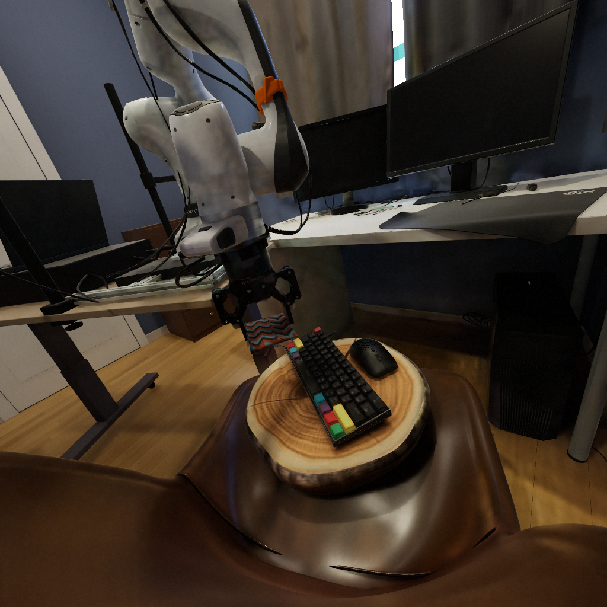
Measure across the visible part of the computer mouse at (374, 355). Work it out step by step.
Actual size ~ 6.3 cm
Opposite edges: (362, 368), (384, 346)
Size in the image = sqrt((384 - 362)**2 + (368 - 346)**2) = 31 px
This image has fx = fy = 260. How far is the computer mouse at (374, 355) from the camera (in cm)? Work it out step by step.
Distance from the camera = focal length * actual size / size in the image = 260 * 6.3 / 31 = 52.8 cm
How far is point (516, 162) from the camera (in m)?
1.098
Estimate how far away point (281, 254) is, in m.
1.208
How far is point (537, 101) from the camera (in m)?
0.795
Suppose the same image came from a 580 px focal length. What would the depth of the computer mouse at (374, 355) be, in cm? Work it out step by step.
Distance from the camera = focal length * actual size / size in the image = 580 * 6.3 / 31 = 117.9 cm
